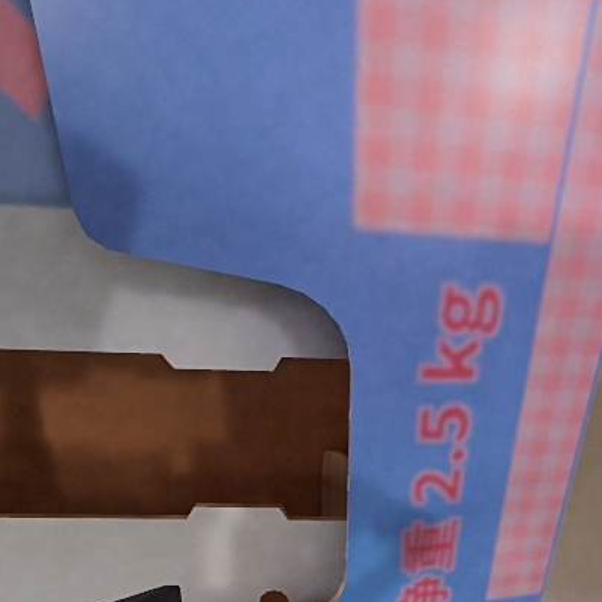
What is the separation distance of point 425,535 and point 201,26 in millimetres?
137

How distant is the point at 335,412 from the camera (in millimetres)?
212

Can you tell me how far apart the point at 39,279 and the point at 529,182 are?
0.441ft

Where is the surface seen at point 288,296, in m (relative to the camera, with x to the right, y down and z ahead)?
(-0.001, 0.001, 0.128)

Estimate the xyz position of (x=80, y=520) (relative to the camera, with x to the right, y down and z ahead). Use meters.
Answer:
(-0.078, 0.083, 0.154)

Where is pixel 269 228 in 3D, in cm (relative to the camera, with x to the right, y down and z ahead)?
(-0.5, -1.3, 10.1)

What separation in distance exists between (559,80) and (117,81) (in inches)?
3.59

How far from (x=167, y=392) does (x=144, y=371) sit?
0.048 feet

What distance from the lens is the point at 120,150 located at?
0.329 feet

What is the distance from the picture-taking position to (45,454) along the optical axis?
239mm

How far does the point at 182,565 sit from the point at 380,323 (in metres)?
0.123

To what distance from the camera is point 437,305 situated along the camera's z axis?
10.3cm

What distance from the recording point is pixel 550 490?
111 millimetres

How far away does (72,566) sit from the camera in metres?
0.156

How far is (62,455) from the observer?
238 mm

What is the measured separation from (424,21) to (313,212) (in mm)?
43

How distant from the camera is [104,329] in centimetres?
14.0

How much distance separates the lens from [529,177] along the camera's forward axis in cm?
9.8
